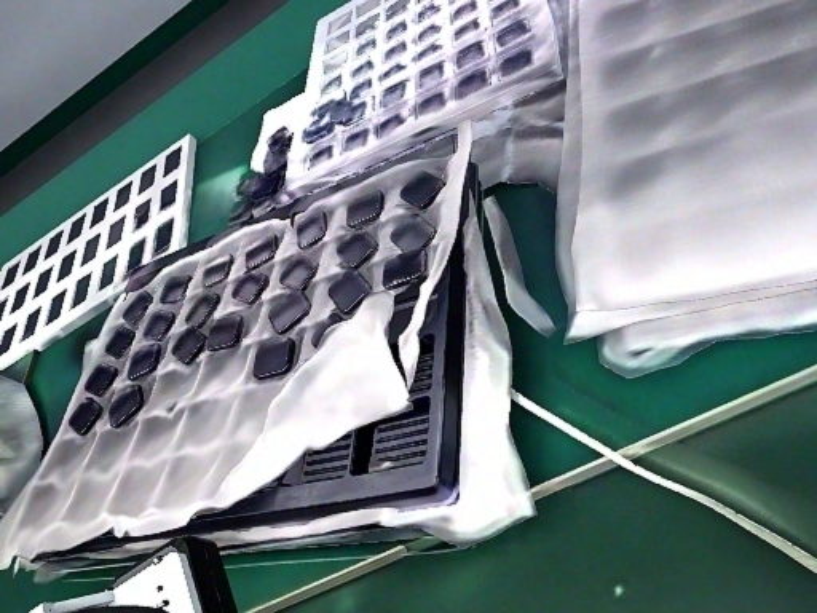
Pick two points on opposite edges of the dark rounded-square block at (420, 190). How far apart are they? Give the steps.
True size: about 4.0 cm
Edge pixels: (411, 204), (432, 174)
Size in pixels = sqrt((432 - 411)^2 + (204 - 174)^2) = 37 px
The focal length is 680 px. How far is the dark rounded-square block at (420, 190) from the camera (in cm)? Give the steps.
Distance from the camera = focal length * true size / size in pixels = 680 * 4.0 / 37 = 73.5 cm
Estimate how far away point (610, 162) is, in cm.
59.1
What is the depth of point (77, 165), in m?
1.49
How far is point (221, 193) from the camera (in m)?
1.06
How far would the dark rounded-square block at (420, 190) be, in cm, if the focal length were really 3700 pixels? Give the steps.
Distance from the camera = focal length * true size / size in pixels = 3700 * 4.0 / 37 = 400.0 cm
